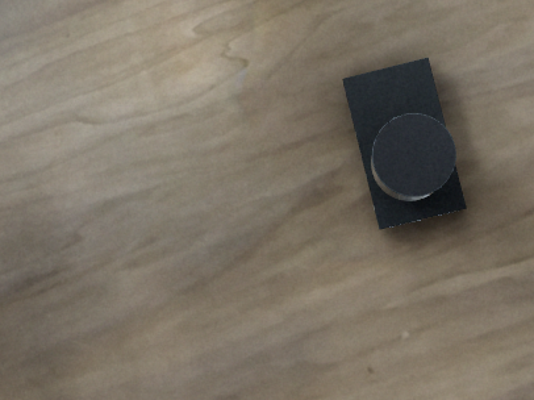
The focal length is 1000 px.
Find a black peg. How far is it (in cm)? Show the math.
Location: (386, 104)
Edges: (387, 67), (424, 219)
Apparent size = √((424 - 387)² + (219 - 67)²) = 156 px
Actual size ≈ 11.6 cm
Distance = focal length × actual size / apparent size = 1000 × 11.6 / 156 = 74.4 cm
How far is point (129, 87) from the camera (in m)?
0.79
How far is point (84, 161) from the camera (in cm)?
78.4
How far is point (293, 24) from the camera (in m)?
0.78
